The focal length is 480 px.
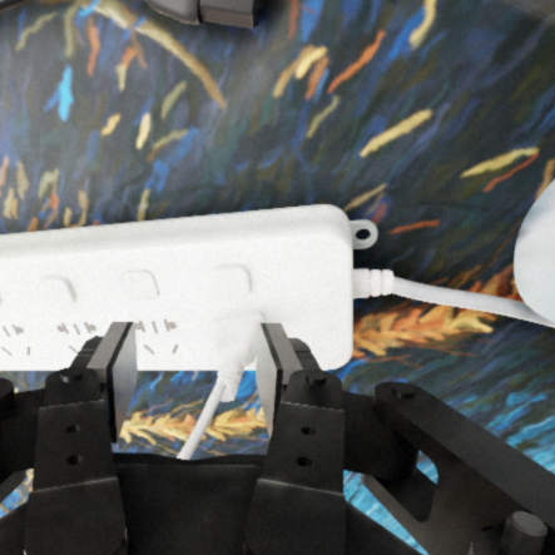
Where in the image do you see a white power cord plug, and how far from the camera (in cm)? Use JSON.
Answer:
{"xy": [243, 332], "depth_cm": 20.1}

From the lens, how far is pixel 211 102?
0.631 ft

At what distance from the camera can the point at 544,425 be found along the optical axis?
0.28 meters

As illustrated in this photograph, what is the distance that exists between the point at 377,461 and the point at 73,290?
161 millimetres

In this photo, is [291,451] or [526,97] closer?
[291,451]

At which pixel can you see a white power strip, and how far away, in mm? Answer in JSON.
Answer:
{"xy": [0, 322], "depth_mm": 227}

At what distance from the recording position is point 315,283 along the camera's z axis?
202 millimetres

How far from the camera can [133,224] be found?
8.57 inches

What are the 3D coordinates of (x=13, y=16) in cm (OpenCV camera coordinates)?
(-10.0, -9.8, 17.8)

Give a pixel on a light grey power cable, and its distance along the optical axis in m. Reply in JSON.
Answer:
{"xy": [511, 307], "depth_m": 0.221}

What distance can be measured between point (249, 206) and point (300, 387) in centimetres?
12.2

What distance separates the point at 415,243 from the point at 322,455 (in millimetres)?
160

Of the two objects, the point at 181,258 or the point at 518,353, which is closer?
the point at 181,258

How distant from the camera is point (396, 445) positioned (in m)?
0.11

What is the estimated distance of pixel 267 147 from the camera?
199 millimetres

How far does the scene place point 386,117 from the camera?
194 millimetres

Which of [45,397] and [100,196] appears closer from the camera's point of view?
[45,397]

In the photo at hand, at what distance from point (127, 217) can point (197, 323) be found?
60mm

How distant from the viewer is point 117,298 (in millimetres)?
213

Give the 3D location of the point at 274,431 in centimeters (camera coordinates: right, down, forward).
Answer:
(-0.1, 2.7, 8.1)
